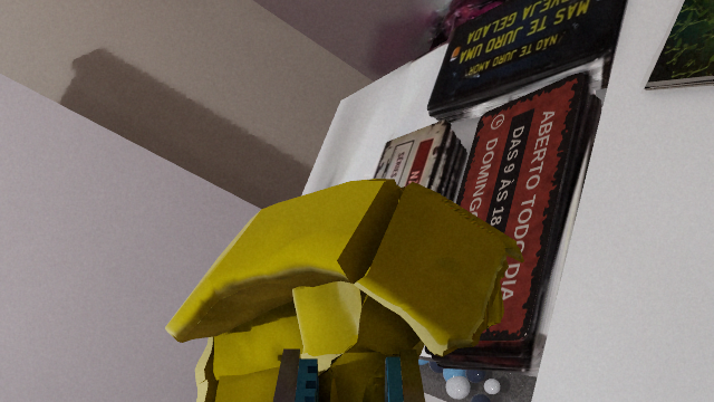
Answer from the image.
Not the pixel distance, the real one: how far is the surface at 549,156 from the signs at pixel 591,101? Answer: 7.8cm.
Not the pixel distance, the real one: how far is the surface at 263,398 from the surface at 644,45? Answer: 57.2cm.
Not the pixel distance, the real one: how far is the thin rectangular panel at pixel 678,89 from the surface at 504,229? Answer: 20.6cm.
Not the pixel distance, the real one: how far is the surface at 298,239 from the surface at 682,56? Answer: 51.7cm.
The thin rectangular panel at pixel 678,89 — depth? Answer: 53.5cm.
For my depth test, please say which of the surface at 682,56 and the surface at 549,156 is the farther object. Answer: The surface at 549,156.
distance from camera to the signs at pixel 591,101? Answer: 64.8cm.
